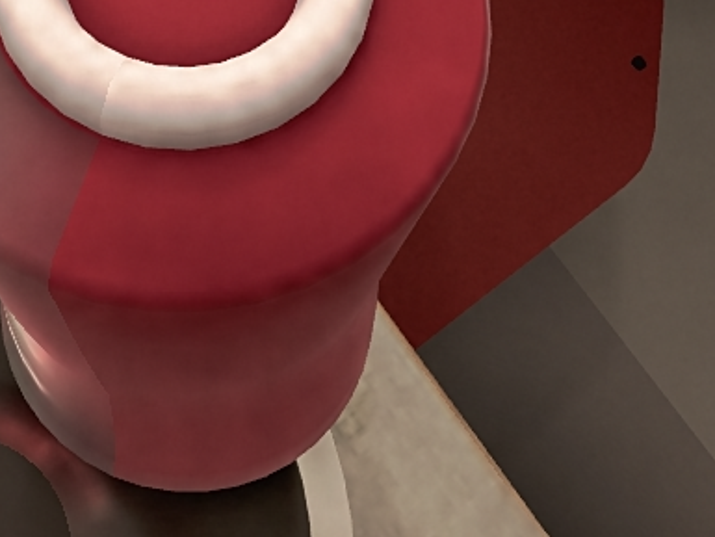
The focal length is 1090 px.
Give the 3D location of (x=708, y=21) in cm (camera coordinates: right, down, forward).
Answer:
(39.0, -27.7, 124.6)

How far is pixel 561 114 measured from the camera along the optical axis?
940 mm

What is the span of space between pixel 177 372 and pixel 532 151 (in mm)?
865

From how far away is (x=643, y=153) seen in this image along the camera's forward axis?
0.95m

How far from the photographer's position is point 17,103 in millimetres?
62

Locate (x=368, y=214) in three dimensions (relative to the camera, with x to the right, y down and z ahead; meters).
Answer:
(0.001, -0.003, 0.066)

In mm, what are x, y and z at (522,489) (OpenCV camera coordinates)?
(165, 222, 1139)

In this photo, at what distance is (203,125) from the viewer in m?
0.06

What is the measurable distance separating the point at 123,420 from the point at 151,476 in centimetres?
3.1

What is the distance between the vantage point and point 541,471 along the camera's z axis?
45.09 inches

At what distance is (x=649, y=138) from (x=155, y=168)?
93.3 centimetres

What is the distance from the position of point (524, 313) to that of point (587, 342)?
0.239 ft

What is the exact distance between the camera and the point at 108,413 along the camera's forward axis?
12.1 centimetres

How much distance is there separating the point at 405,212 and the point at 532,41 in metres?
0.91

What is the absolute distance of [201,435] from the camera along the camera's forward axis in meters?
0.12

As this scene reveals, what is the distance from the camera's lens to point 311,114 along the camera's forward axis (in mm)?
64

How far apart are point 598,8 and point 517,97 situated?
0.11 meters

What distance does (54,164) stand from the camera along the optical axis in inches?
2.43
